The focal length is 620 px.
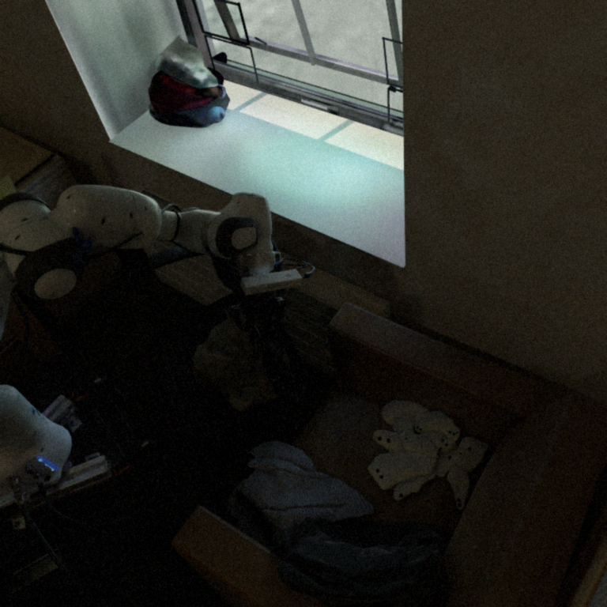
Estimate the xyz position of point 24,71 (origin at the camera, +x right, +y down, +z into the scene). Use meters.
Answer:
(-1.020, -0.847, 2.257)

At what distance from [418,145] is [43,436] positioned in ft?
3.38

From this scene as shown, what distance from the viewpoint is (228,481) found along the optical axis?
2.13 m

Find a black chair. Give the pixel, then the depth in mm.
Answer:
(289, 399), 1745 mm

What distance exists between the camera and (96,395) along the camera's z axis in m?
1.60

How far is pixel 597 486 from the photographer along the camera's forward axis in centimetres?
179.1

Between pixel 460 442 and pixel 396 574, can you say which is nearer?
pixel 396 574

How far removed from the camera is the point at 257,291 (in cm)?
133.3

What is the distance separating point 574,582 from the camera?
1260 mm

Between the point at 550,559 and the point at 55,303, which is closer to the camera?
the point at 550,559

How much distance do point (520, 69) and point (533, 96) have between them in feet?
0.18

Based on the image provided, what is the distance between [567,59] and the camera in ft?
3.30

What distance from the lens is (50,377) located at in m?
1.66

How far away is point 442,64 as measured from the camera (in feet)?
3.79

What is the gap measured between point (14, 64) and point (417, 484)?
6.623ft

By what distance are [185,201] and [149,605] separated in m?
1.33

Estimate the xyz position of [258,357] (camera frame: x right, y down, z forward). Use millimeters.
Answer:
(-137, 163, 1866)

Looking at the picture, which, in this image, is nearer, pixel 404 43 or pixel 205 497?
pixel 404 43

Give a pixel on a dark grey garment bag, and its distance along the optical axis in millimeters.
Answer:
[408, 548], 1346 millimeters
